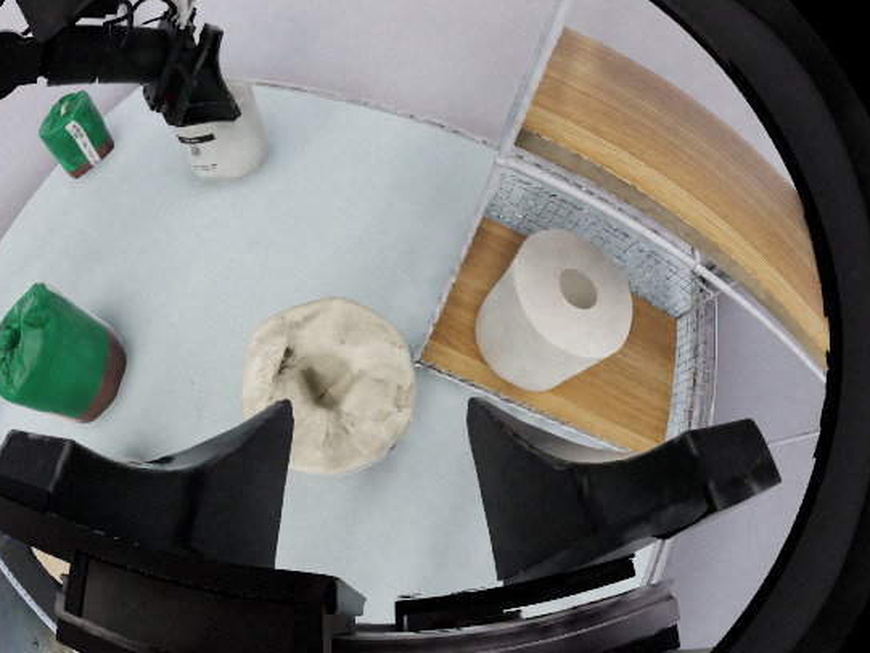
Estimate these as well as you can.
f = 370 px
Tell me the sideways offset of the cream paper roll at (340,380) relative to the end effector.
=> left: 1.1 in
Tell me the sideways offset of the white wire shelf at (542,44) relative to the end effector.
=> right: 2.0 in
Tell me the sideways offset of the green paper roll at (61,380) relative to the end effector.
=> left: 11.3 in
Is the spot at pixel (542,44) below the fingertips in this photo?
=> no
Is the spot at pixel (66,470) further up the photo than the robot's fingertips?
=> no
